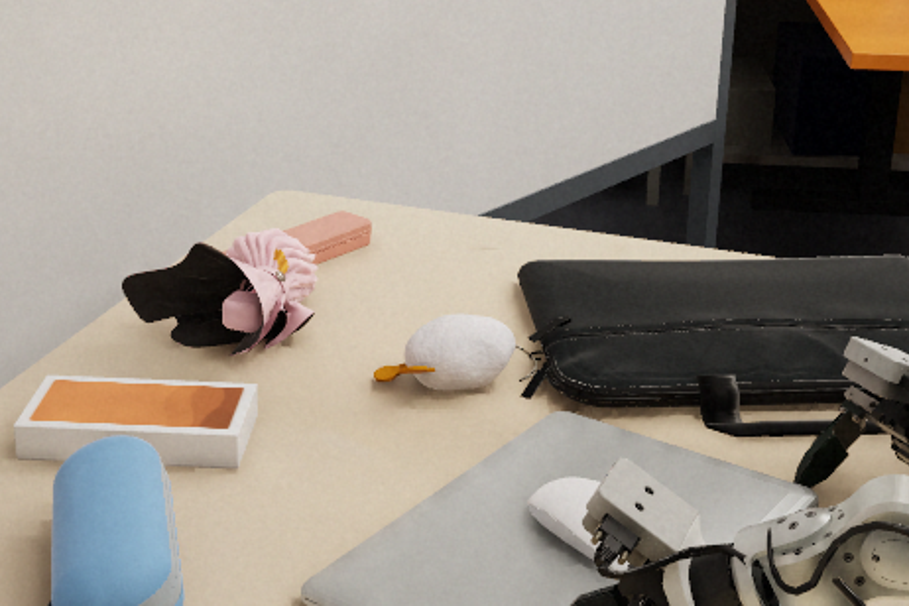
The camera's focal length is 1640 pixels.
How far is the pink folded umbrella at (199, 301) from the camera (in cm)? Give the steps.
True span ≈ 16.3 cm
Edge pixels: (136, 314), (316, 279)
Span in the image = √((316 - 136)² + (314 - 279)²) = 183 px
Distance from the camera = focal length · true span / span in the image = 1640 · 16.3 / 183 = 146.1 cm
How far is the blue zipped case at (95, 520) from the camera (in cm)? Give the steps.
True span ≈ 7.6 cm
Edge pixels: (53, 520), (175, 520)
Span in the image = 175 - 53 = 122 px
Distance from the camera = focal length · true span / span in the image = 1640 · 7.6 / 122 = 102.2 cm
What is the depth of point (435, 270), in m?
1.607
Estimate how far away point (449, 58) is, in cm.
225.2
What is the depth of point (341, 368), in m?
1.389
